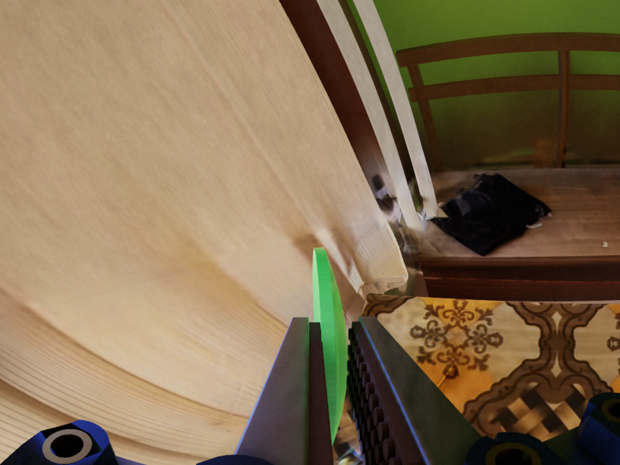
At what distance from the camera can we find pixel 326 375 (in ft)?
0.209

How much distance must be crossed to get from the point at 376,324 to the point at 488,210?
1.001 m

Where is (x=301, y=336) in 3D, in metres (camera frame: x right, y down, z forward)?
(-0.002, 0.023, 0.067)

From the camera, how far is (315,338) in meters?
0.068

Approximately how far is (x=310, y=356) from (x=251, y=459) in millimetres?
36

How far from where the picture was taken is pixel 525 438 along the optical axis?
0.022m

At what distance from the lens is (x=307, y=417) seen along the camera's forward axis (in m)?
0.037

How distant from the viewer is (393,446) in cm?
3.3

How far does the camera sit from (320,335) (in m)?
0.070

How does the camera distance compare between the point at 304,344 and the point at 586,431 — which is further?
the point at 304,344

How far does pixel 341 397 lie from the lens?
0.069m

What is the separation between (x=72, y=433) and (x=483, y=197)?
43.64 inches

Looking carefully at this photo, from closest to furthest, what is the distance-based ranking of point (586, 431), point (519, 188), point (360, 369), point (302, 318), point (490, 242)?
point (586, 431)
point (360, 369)
point (302, 318)
point (490, 242)
point (519, 188)

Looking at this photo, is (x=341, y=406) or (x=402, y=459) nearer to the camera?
(x=402, y=459)

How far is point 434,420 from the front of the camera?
0.034 m

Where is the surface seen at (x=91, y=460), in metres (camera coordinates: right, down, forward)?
(-0.021, 0.022, 0.018)
